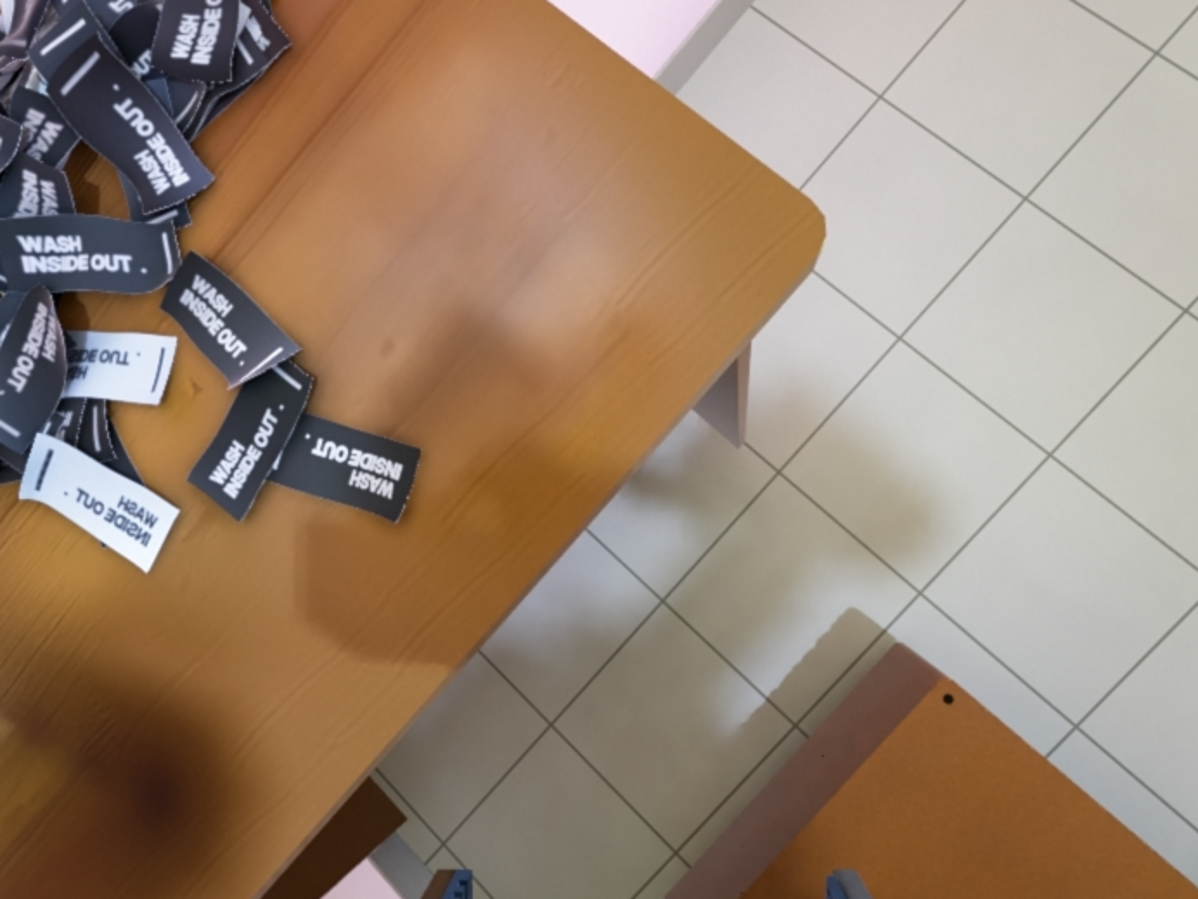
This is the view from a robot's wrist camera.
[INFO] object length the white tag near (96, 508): 8.4 cm
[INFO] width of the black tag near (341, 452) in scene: 3.9 cm
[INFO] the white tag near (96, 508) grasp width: 3.6 cm
